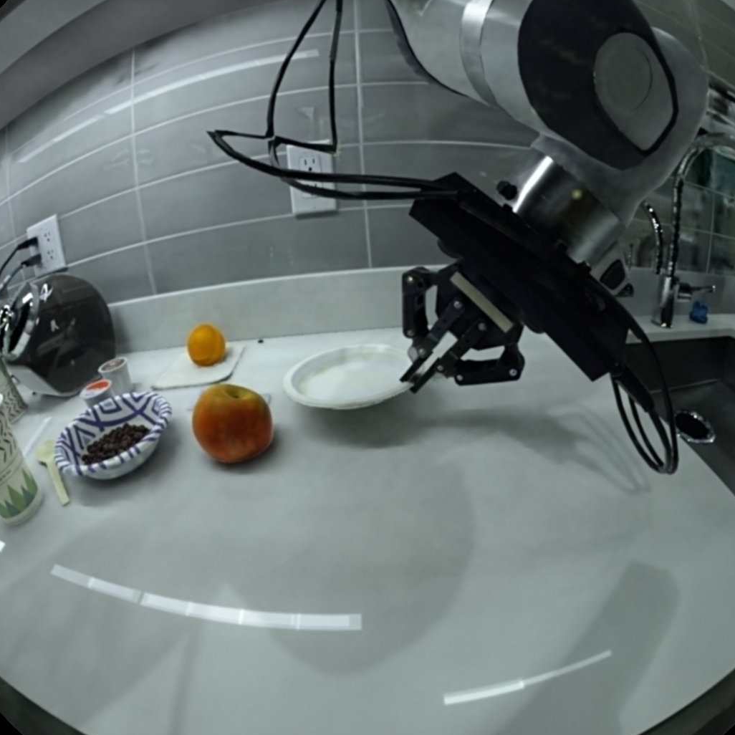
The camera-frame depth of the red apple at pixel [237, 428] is 29 cm.
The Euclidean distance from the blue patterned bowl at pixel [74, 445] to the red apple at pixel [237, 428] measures 22 cm.
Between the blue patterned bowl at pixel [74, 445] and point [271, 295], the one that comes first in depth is the blue patterned bowl at pixel [74, 445].
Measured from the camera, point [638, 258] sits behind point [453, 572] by 35 cm.
